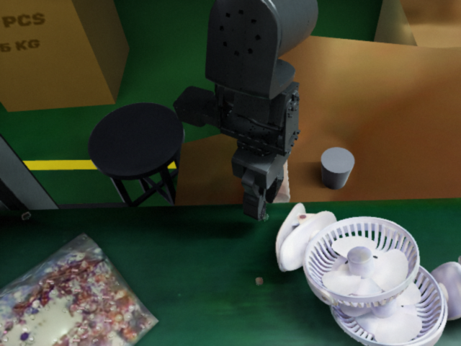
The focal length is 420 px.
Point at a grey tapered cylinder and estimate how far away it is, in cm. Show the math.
Position in the image: (338, 160)
Opposite edges: (337, 147), (337, 189)
Size in pixels = 189 − 147 = 42 px
Physical size ≈ 9.5 cm
Depth = focal length × physical size ÷ size in pixels = 420 × 9.5 ÷ 42 = 95.0 cm
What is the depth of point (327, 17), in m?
2.307
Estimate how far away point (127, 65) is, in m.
2.211
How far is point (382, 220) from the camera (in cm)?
60.3
